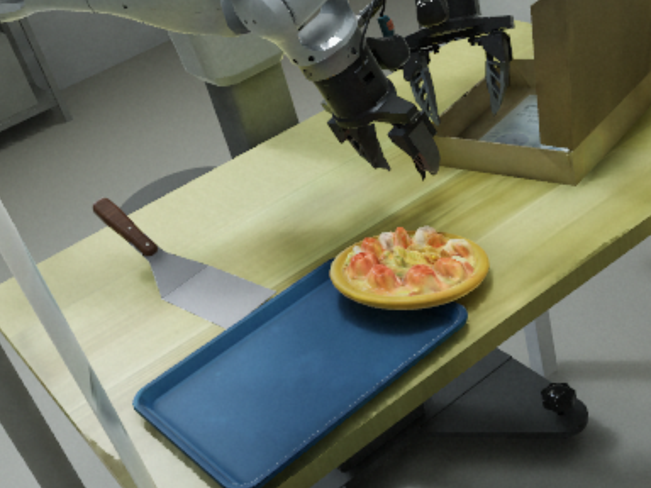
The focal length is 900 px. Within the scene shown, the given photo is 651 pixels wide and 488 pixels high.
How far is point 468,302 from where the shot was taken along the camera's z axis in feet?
3.06

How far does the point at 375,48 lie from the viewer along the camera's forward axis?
3.138 feet

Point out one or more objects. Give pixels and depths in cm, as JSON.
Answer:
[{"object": "silver spatula", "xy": [197, 280], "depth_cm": 110.7}, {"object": "brown cardboard pizza box", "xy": [587, 14], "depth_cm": 98.3}, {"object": "blue tray", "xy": [302, 348], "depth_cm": 93.5}]

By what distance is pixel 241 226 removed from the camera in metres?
1.20

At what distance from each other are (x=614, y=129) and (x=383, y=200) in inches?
11.74

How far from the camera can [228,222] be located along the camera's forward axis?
1.21 meters

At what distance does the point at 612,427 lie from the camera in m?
1.71

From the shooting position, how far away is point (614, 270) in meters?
2.11

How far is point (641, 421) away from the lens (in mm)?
1703

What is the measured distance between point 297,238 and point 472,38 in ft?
1.06

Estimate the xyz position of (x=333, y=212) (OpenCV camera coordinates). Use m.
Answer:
(0.010, -0.040, 1.163)

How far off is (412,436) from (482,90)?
0.77 metres

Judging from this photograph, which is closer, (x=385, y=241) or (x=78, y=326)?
(x=385, y=241)

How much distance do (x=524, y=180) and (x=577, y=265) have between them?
197 millimetres

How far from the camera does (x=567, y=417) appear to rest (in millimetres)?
1684

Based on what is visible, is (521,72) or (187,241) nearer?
(187,241)

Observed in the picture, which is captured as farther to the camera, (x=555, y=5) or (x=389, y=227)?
(x=389, y=227)

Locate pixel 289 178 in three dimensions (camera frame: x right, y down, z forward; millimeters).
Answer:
(-51, -92, 1276)
